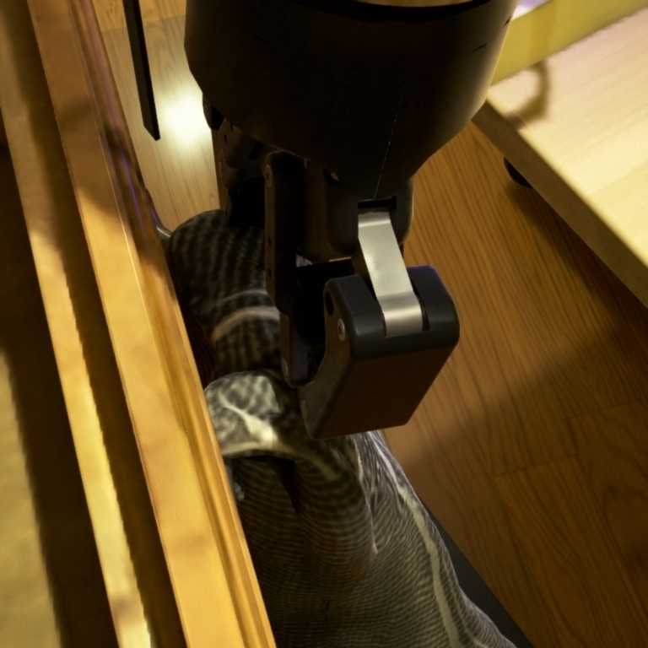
Query: Is the surface at (313, 580) farther from the camera than the surface at (277, 202), or is it the other way around?
Result: the surface at (313, 580)
Query: Please tell me the depth of the surface at (175, 232) as seen from the camera. Use cm.
Result: roughly 44 cm
Query: which is nearer, the surface at (63, 107) or the surface at (483, 246)
Result: the surface at (63, 107)
Query: Distance from camera: which is greater, the surface at (161, 207) or the surface at (490, 595)?
Result: the surface at (161, 207)
